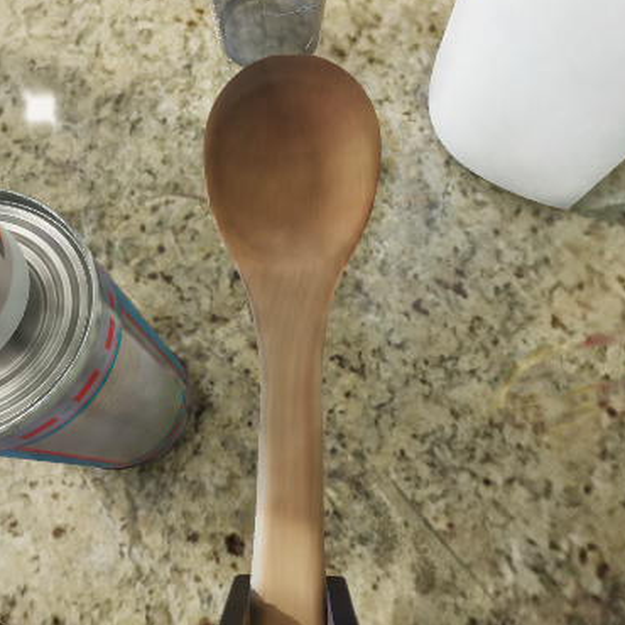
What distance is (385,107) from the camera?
0.994ft

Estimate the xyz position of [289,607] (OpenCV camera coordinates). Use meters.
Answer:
(-0.007, 0.085, 0.095)

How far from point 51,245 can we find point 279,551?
0.108 metres

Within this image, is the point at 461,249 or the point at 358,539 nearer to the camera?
the point at 358,539

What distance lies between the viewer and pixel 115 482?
182 millimetres

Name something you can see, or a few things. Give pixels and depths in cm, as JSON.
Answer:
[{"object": "wooden spoon", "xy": [294, 147], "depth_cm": 17.4}]

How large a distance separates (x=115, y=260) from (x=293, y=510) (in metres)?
0.192

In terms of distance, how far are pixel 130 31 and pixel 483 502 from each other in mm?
378

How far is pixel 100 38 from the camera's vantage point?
31.3 centimetres

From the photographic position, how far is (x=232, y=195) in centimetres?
16.0

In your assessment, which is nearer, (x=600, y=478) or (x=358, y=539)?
(x=358, y=539)

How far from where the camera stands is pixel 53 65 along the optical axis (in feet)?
0.983

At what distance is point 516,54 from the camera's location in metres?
0.227

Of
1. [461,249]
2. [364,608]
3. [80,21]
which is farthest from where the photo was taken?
[80,21]

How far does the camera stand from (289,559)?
100 mm

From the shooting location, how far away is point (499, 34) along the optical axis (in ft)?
0.755

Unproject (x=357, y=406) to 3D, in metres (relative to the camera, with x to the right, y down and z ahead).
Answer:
(0.023, 0.057, 0.209)

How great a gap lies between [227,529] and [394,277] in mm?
169
